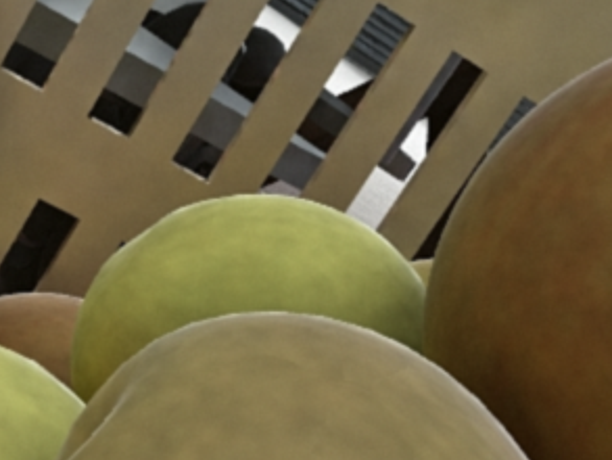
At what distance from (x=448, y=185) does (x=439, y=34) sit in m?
0.023

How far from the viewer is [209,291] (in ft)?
0.332

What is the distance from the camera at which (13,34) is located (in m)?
0.140

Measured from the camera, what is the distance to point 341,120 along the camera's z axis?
456 mm

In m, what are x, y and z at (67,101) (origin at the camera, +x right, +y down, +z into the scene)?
(-0.033, -0.018, 0.144)

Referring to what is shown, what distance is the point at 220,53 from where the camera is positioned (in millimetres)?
148

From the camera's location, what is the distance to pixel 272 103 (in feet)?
0.501

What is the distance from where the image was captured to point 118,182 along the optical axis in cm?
15.0

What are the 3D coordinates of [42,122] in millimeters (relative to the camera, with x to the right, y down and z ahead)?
(-36, -15, 144)

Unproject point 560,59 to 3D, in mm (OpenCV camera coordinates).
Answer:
(37, -25, 163)

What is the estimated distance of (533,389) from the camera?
0.269 ft

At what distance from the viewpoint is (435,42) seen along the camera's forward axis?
0.157 m

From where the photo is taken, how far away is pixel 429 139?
60.3cm
